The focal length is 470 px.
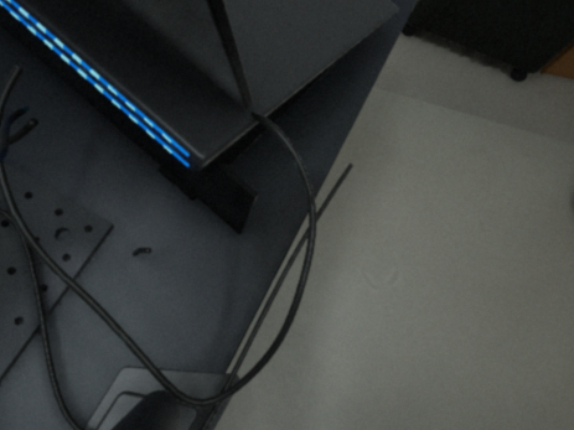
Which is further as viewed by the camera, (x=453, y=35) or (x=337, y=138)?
(x=453, y=35)

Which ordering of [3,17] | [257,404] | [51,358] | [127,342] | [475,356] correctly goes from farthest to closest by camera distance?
[475,356], [257,404], [3,17], [51,358], [127,342]

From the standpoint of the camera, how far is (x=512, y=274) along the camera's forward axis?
1.296m

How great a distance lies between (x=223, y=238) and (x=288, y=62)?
15.2 cm

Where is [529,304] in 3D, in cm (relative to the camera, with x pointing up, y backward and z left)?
(-24.2, -128.0, -66.2)

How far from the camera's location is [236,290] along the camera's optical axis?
1.274ft

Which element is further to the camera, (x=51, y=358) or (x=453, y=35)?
(x=453, y=35)

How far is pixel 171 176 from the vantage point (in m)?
0.398

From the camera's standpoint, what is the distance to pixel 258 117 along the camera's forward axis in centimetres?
29.7

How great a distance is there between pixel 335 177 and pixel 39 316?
39.17 inches

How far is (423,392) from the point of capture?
3.799 ft

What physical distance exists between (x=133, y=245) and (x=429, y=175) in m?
1.097

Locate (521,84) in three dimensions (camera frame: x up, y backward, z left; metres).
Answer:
(0.430, -1.503, -0.773)

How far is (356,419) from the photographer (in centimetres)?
111.2

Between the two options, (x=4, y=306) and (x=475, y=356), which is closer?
(x=4, y=306)

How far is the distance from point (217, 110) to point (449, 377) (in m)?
1.094

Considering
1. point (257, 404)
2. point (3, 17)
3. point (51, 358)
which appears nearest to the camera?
point (51, 358)

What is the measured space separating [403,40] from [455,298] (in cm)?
80.7

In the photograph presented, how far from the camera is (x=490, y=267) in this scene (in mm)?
1289

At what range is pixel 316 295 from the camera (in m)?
1.175

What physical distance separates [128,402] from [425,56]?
1.397 meters

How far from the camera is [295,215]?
0.416 metres

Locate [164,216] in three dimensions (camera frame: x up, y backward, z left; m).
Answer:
(0.000, -0.394, 0.100)
